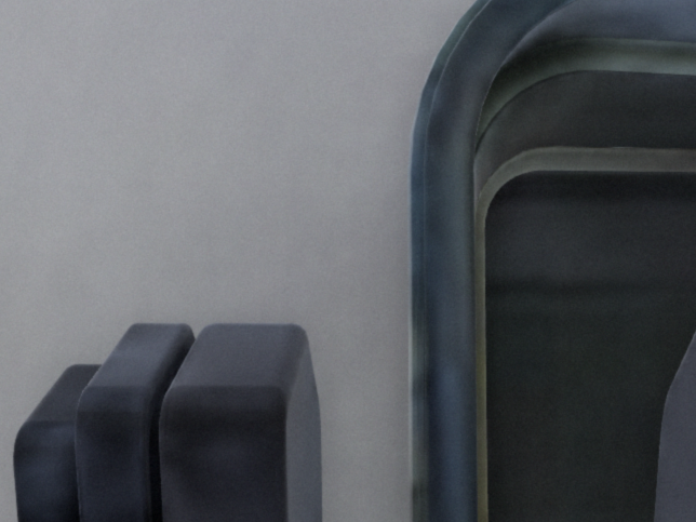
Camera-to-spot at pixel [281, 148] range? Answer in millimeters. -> around 180 mm
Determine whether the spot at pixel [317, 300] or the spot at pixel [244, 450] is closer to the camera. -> the spot at pixel [244, 450]
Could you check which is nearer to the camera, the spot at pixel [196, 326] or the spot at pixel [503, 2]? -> the spot at pixel [503, 2]
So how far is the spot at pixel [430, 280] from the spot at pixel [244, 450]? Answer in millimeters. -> around 35 mm
